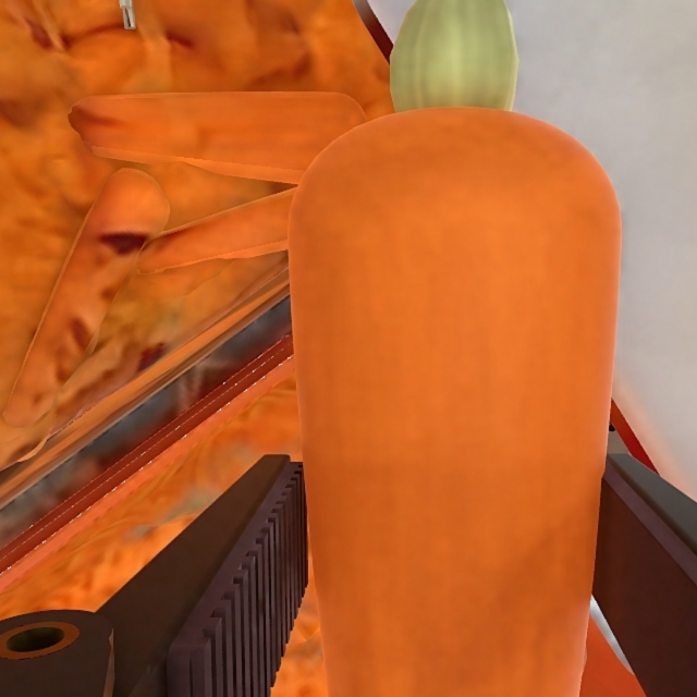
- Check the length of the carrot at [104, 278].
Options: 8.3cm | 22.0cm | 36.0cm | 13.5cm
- 13.5cm
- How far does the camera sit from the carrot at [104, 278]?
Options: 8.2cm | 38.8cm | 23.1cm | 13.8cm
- 38.8cm
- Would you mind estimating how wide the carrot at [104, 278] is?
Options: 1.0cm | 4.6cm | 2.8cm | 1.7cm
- 2.8cm
